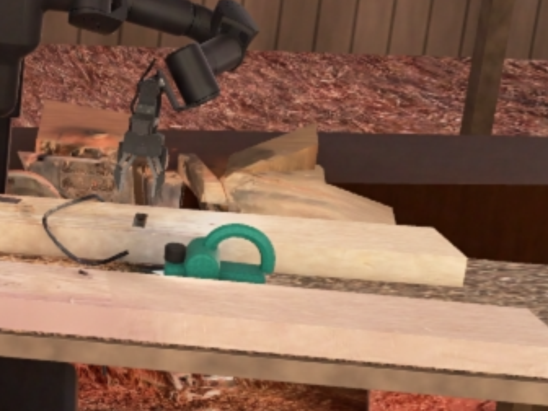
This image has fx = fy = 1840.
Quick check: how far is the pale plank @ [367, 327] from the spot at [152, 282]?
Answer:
0.42 meters
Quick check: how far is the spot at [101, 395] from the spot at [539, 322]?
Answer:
1.72 meters
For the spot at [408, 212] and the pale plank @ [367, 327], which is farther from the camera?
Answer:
The spot at [408, 212]
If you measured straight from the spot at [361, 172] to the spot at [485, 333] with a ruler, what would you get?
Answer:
2.05 meters
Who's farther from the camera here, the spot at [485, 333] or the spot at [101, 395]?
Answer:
The spot at [101, 395]
